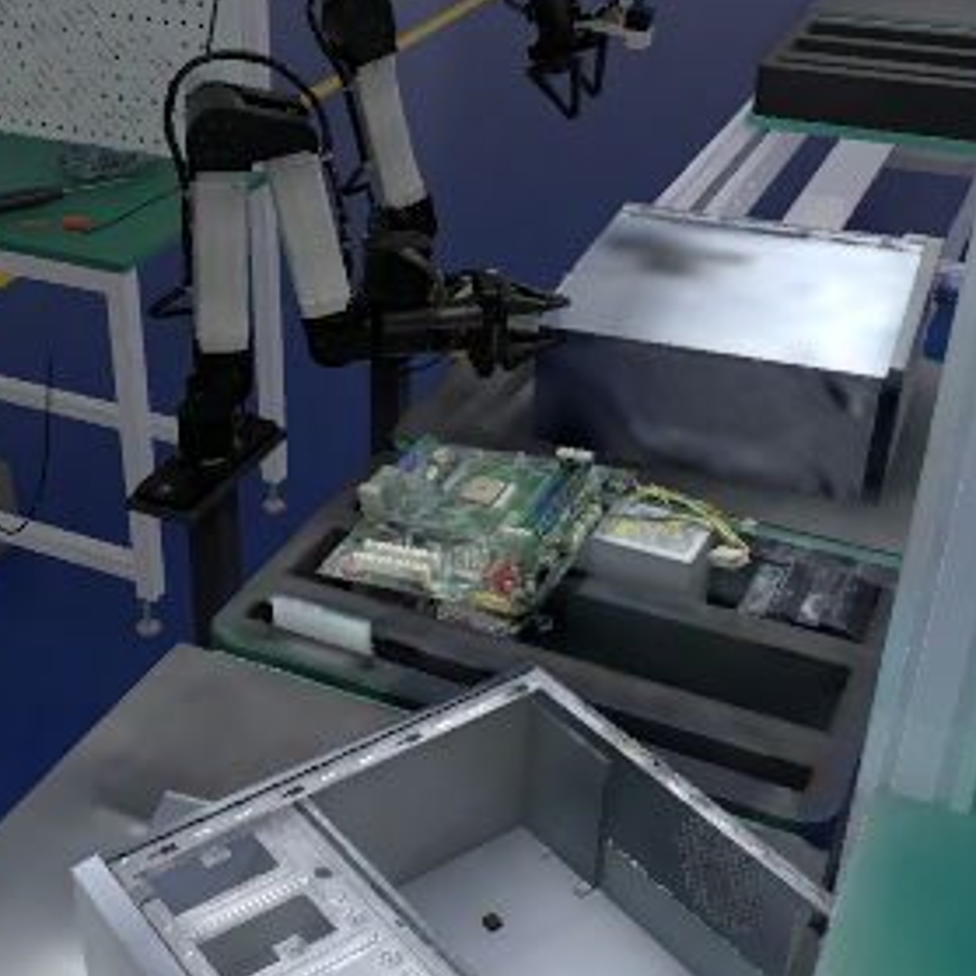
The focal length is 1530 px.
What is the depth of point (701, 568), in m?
1.507
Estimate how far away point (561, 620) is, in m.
1.515
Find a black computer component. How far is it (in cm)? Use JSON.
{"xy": [834, 610], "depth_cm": 144.6}
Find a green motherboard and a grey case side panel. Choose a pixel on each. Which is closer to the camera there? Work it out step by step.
Green motherboard: pixel (491, 543), depth ≈ 151.9 cm
Grey case side panel: pixel (662, 271), depth ≈ 173.2 cm
Comparison: 151.9 < 173.2
Closer to the camera: green motherboard
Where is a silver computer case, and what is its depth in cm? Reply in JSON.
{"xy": [820, 439], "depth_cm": 157.7}
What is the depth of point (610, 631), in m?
1.491
